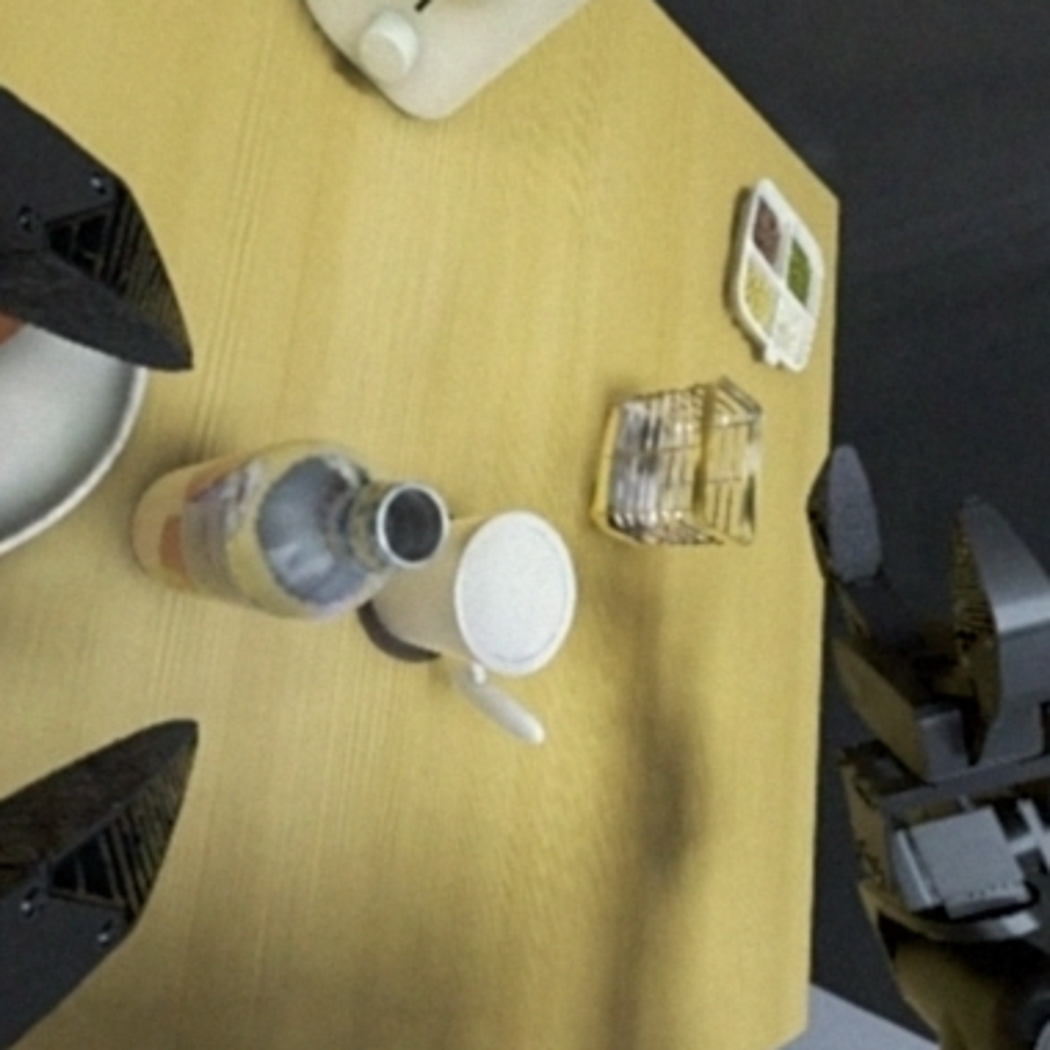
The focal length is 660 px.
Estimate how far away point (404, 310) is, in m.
0.43
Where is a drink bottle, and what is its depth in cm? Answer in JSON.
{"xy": [324, 515], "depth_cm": 20.3}
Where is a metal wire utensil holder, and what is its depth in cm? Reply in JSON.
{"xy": [645, 432], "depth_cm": 58.0}
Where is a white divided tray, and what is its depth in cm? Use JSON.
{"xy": [772, 266], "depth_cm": 70.9}
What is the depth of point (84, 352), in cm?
30.5
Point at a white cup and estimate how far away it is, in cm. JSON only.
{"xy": [495, 598], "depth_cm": 34.2}
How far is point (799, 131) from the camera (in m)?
0.89
